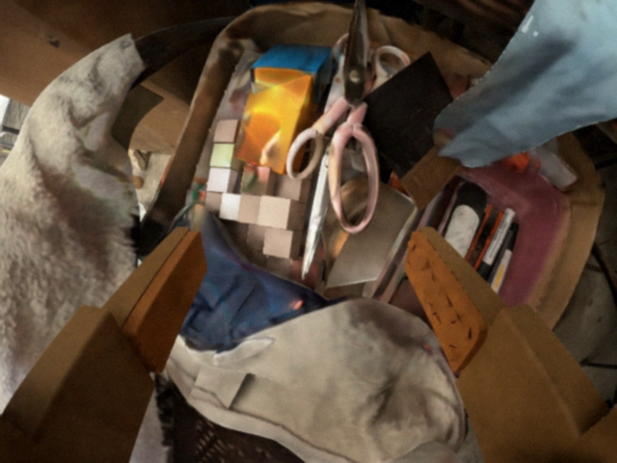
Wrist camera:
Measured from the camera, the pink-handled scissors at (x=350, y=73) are 18.6cm away.
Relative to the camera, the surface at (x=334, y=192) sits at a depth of 19.5cm.
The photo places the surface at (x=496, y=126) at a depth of 12.6cm.
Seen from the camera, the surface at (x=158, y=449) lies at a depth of 14.2cm.
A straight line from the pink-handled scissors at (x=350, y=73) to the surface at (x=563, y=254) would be 29.8cm long.
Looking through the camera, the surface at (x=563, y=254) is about 20.6cm away.
